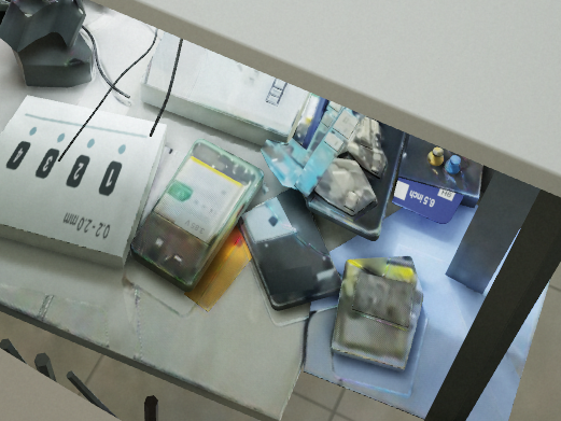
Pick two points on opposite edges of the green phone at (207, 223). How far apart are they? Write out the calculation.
True size ≈ 10.7 cm
Edge pixels: (161, 194), (248, 249)
Size in pixels = √((248 − 161)² + (249 − 194)²) = 103 px
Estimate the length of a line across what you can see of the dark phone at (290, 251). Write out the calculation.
True size ≈ 7.7 cm
Edge pixels: (255, 266), (321, 238)
Size in pixels = √((321 − 255)² + (266 − 238)²) = 72 px
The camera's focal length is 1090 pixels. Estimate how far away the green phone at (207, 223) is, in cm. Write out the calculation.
Depth = focal length × true size ÷ size in pixels = 1090 × 10.7 ÷ 103 = 113.2 cm
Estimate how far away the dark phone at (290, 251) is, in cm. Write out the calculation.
Depth = focal length × true size ÷ size in pixels = 1090 × 7.7 ÷ 72 = 116.6 cm
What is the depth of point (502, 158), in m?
0.541
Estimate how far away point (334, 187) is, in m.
1.135
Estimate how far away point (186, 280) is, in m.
1.089
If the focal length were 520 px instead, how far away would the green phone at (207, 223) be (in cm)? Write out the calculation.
Depth = focal length × true size ÷ size in pixels = 520 × 10.7 ÷ 103 = 54.0 cm
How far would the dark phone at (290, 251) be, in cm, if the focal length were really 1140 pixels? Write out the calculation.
Depth = focal length × true size ÷ size in pixels = 1140 × 7.7 ÷ 72 = 121.9 cm
